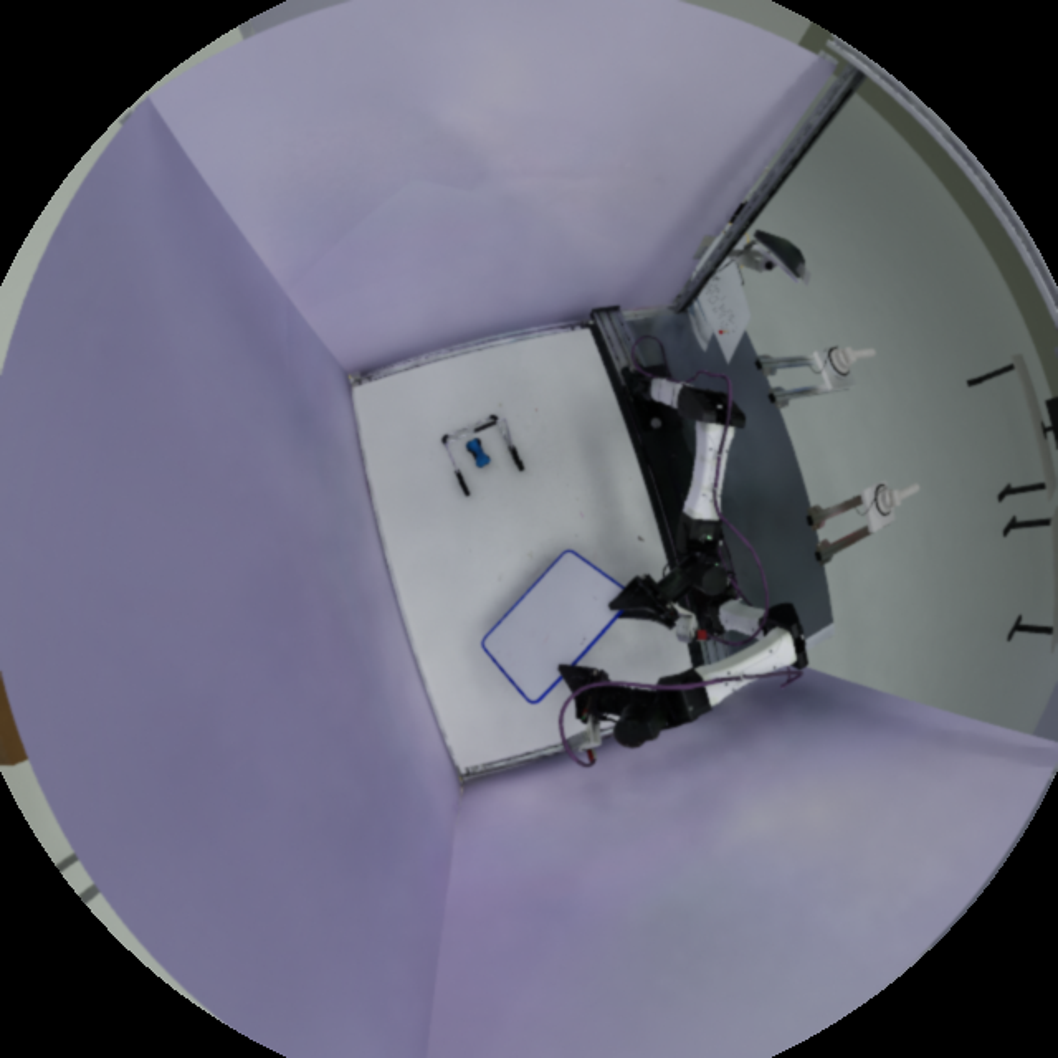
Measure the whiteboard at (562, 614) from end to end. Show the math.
Real span ≈ 30.0 cm
Opposite edges: (506, 676), (603, 572)
Span in pixels = √((603 − 506)² + (676 − 572)²) = 142 px
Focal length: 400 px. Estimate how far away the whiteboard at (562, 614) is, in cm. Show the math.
Depth = focal length × real span ÷ span in pixels = 400 × 30.0 ÷ 142 = 84.5 cm
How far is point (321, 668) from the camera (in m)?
0.486
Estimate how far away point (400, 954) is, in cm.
29.3
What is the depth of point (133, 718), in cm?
15.9
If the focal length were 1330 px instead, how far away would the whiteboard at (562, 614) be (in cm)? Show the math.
Depth = focal length × real span ÷ span in pixels = 1330 × 30.0 ÷ 142 = 281.0 cm
